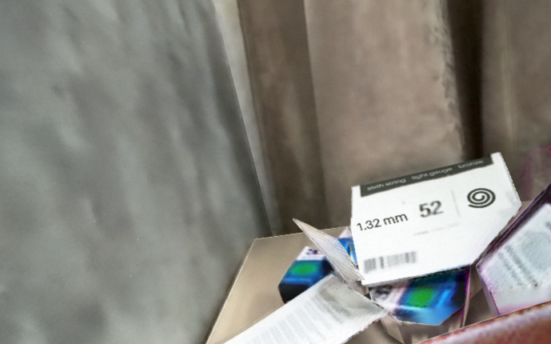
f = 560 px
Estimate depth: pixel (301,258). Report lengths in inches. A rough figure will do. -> The depth is 14 inches.
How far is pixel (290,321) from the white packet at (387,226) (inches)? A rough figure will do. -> roughly 3 inches
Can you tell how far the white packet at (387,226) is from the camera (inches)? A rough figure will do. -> The depth is 14 inches.
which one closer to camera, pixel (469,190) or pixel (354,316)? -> Pixel (354,316) sits closer.
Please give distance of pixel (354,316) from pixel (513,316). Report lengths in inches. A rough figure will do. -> Around 8 inches.
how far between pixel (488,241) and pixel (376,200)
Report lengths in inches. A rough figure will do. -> Around 3 inches.
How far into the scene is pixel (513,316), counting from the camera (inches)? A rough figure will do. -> I'd estimate 3 inches.
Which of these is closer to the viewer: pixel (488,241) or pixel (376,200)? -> Pixel (488,241) is nearer the lens.
